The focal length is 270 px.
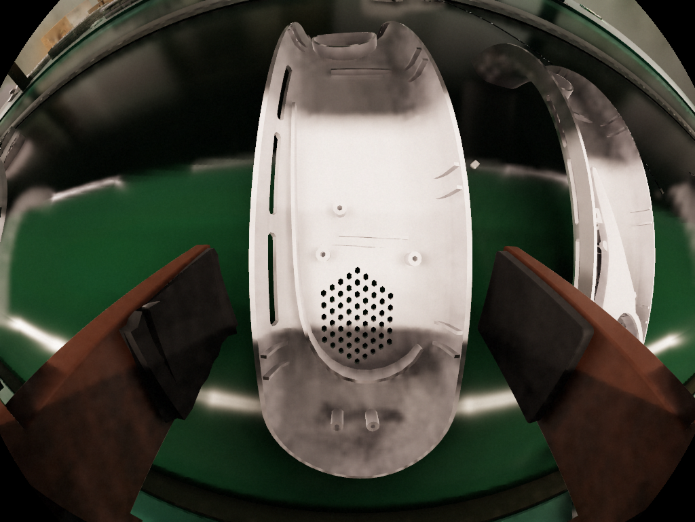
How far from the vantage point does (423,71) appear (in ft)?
0.223

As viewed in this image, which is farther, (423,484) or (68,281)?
(68,281)

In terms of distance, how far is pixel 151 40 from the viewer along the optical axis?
18.6cm

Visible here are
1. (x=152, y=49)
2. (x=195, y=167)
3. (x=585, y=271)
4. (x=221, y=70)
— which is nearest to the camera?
(x=585, y=271)

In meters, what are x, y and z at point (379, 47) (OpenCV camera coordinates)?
(0.013, -0.088, 0.085)

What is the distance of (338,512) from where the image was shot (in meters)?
0.068

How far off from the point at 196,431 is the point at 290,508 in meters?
0.046

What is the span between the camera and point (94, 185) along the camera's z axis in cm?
11.4

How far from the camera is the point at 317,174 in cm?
7.7

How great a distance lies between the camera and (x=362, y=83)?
0.081 metres

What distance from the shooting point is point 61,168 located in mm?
125

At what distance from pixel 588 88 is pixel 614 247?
0.085 meters

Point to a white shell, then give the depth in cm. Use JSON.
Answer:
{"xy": [407, 167], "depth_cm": 7.6}

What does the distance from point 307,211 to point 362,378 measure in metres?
0.051

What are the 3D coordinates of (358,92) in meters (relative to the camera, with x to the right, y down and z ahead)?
(0.004, -0.059, 0.080)

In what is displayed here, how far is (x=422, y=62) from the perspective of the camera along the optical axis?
2.53 inches

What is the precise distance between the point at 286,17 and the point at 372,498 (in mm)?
327

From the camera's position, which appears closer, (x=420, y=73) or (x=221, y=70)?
(x=420, y=73)
